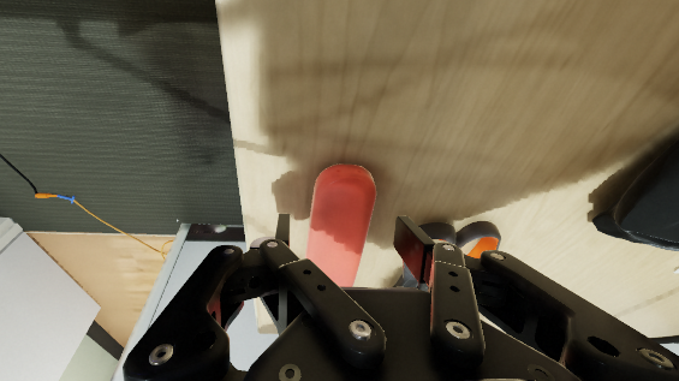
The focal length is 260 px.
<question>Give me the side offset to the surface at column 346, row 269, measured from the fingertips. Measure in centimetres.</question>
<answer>0.8 centimeters right</answer>
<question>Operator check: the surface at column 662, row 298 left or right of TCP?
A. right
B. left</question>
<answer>A</answer>
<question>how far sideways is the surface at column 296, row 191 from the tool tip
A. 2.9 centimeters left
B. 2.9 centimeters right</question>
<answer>A</answer>
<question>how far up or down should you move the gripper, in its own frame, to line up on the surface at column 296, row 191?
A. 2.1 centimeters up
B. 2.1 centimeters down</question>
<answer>A</answer>
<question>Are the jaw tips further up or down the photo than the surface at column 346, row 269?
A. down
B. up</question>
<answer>B</answer>
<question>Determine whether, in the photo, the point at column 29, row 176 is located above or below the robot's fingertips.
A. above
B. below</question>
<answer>A</answer>
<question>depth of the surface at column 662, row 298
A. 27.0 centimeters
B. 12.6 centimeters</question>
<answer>A</answer>
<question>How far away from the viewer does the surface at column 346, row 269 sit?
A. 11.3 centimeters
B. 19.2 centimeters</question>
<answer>B</answer>
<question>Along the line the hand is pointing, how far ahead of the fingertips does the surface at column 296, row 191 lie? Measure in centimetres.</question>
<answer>0.6 centimeters</answer>
